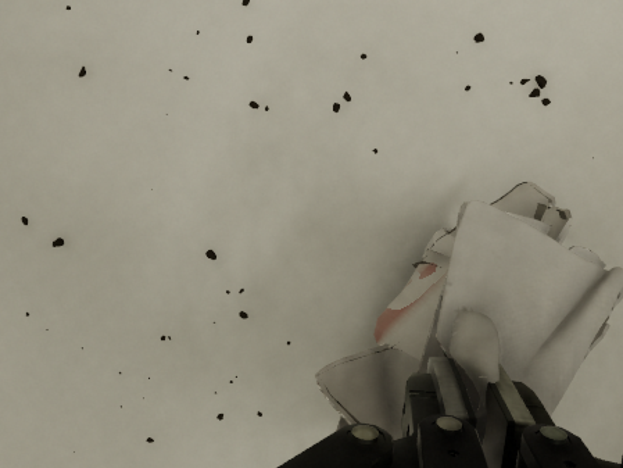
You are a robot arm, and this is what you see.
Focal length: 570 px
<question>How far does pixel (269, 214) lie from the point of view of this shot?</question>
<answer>around 29.3 cm</answer>
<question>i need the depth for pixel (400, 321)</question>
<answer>around 24.3 cm</answer>
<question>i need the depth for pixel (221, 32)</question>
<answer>around 27.7 cm</answer>
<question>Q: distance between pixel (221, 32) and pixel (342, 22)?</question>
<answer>around 5.9 cm</answer>
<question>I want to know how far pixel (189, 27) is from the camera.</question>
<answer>around 27.6 cm</answer>
